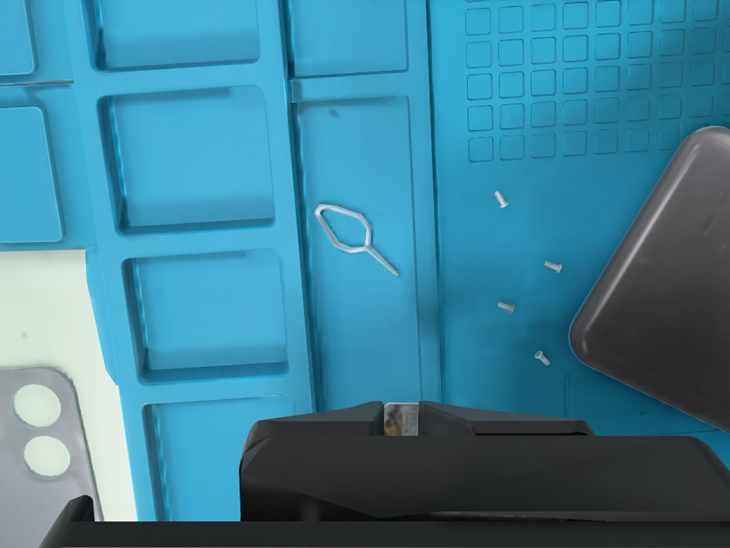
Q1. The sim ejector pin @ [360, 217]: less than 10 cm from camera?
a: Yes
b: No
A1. b

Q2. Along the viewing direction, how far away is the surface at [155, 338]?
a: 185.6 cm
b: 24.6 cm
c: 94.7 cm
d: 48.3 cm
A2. b

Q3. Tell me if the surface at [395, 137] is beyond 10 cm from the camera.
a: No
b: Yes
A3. b

